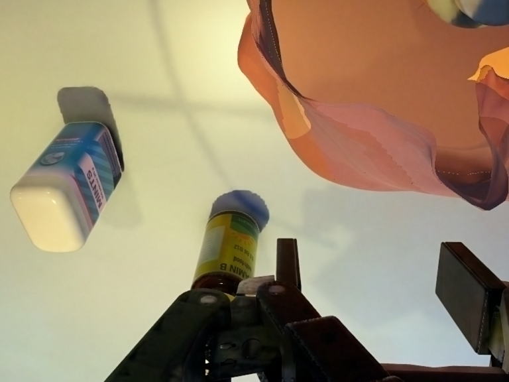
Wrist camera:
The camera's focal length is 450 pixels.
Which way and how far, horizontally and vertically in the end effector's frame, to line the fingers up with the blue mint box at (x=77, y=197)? Left by 16.8 cm; down by 1.6 cm.
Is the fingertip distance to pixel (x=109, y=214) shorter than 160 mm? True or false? False.
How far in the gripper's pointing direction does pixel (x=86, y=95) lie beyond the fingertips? ~18.9 cm.
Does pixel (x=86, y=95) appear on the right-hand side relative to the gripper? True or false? False.
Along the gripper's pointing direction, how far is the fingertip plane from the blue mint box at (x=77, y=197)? ~12.8 cm.
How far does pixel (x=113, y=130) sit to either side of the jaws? Left by 16.6 cm.
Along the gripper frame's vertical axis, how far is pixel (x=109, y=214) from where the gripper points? Down by 6.4 cm.
